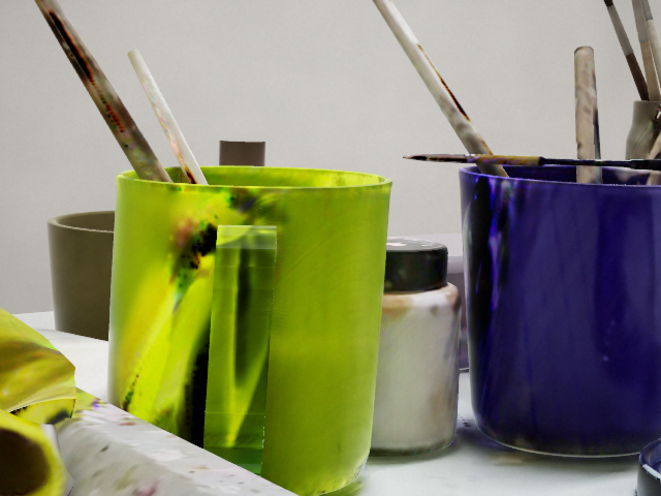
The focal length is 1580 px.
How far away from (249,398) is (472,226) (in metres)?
0.150

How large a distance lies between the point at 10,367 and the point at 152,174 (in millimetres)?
70

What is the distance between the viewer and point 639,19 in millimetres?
860

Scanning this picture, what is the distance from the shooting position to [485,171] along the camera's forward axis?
1.885 feet

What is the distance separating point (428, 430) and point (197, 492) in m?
0.194

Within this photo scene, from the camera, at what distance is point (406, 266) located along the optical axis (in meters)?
0.527

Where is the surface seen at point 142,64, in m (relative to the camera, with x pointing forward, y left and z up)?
(0.524, 0.063, 0.061)

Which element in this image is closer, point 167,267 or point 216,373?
point 216,373

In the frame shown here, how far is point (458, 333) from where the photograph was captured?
1.780 ft

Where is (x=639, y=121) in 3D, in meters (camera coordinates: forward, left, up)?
(0.884, -0.173, 0.071)

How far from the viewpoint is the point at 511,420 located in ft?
1.767

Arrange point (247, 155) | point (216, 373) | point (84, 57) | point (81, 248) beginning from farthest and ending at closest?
1. point (81, 248)
2. point (247, 155)
3. point (84, 57)
4. point (216, 373)

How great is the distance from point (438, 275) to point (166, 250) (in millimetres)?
117

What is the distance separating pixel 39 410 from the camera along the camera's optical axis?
0.426m

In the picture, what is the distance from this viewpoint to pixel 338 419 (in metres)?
0.471

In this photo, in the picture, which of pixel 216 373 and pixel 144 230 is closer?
pixel 216 373

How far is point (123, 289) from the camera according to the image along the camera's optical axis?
18.57 inches
